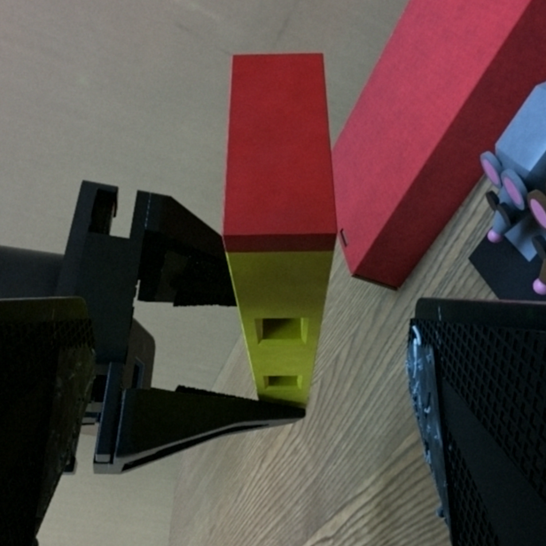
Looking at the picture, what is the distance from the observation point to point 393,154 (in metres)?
0.35

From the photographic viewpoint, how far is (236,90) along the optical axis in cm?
9.8

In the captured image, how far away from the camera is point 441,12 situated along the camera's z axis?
0.34m

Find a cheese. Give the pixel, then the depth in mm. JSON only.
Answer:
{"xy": [278, 195], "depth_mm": 85}

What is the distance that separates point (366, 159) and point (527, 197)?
0.622ft

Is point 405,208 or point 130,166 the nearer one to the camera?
point 405,208

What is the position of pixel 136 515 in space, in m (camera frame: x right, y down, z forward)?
(-0.241, 0.430, 0.842)

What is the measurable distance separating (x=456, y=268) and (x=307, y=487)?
242 millimetres

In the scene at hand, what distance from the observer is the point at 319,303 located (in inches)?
4.20

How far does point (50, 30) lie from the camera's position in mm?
482

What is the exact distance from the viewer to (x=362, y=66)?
1.717 feet

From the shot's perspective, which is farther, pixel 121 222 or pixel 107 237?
pixel 121 222

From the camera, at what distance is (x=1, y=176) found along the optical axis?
0.58 meters

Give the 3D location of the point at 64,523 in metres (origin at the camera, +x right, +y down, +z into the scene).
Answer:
(-0.347, 0.416, 0.789)

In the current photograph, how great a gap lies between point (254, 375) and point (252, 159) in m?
0.09

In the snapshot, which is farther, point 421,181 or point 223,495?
point 223,495

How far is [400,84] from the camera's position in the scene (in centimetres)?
37.1

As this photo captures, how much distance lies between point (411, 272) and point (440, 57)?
15.4 centimetres
